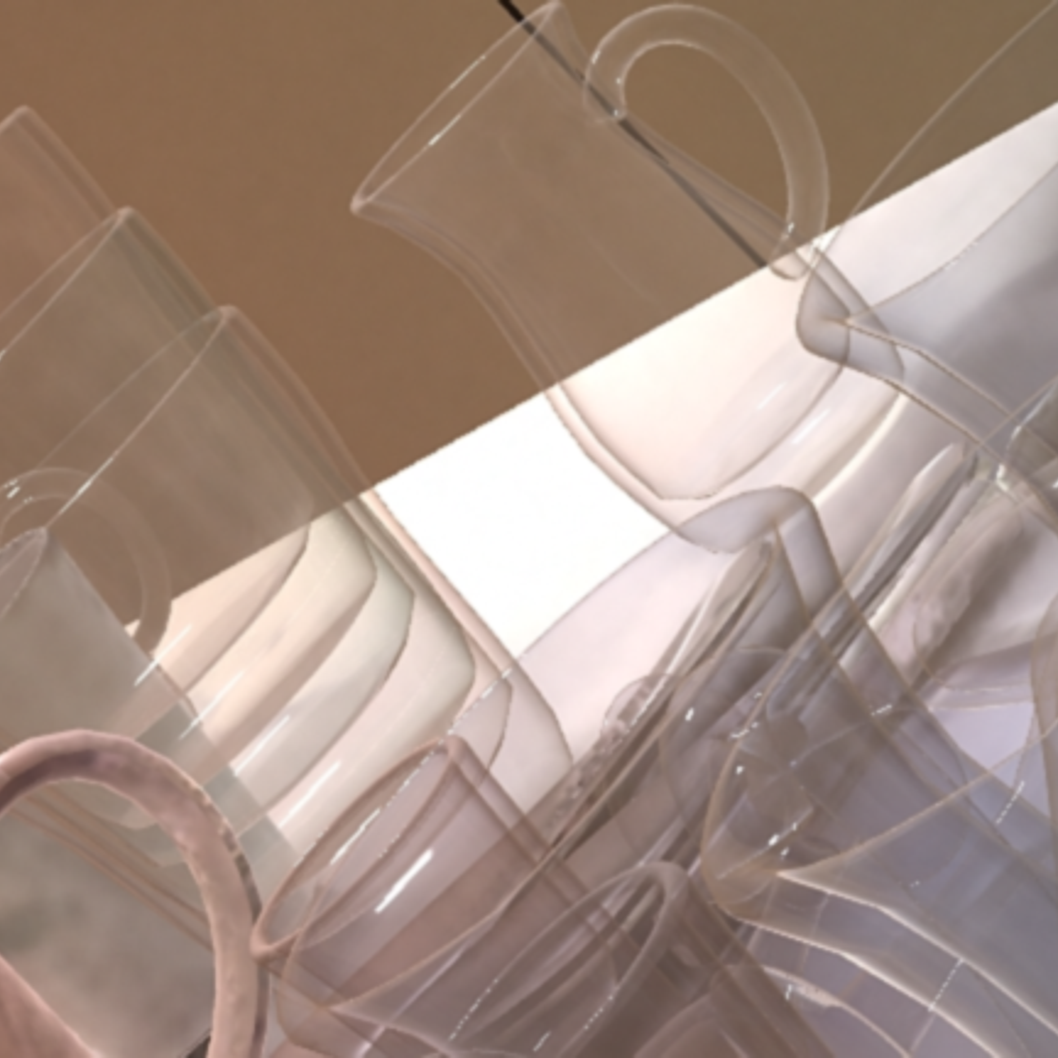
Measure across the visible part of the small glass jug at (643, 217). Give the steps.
Real size ~ 9.4 cm
Opposite edges: (484, 53), (864, 445)
Apparent size = sqrt((864 - 484)**2 + (445 - 53)**2) = 546 px
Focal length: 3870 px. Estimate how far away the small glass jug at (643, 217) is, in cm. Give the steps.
Depth = focal length * real size / apparent size = 3870 * 9.4 / 546 = 66.6 cm
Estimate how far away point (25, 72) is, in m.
2.006
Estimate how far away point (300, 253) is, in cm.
206.3
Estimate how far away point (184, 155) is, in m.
2.041
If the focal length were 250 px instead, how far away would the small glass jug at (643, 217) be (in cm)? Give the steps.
Depth = focal length * real size / apparent size = 250 * 9.4 / 546 = 4.3 cm
